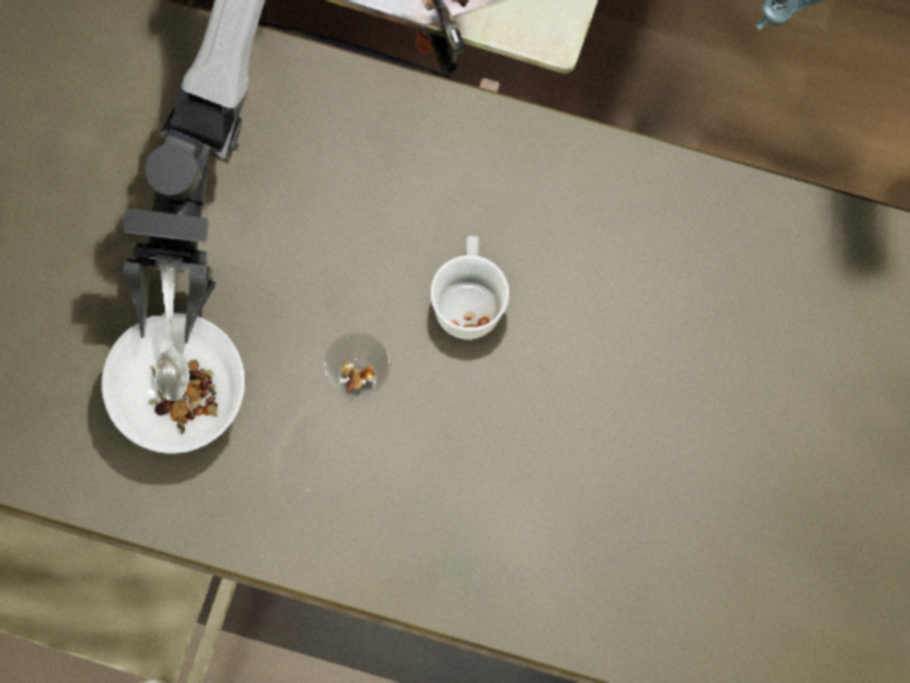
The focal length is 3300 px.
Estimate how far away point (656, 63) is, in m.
4.88
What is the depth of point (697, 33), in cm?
489.7
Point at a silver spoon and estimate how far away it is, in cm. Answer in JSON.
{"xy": [174, 382], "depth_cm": 378.2}
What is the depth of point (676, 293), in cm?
386.0
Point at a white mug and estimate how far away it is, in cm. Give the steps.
Location: (488, 298)
Opposite edges: (442, 326), (495, 264)
Span in the image = sqrt((495 - 442)**2 + (326 - 264)**2) = 82 px
True span ~ 9.3 cm
Distance = focal length * true span / span in the image = 3300 * 9.3 / 82 = 374.3 cm
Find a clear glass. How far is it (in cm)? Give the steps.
Location: (360, 345)
Opposite edges: (334, 341), (380, 388)
Span in the image = sqrt((380 - 334)**2 + (388 - 341)**2) = 66 px
True span ~ 7.6 cm
Distance = focal length * true span / span in the image = 3300 * 7.6 / 66 = 380.0 cm
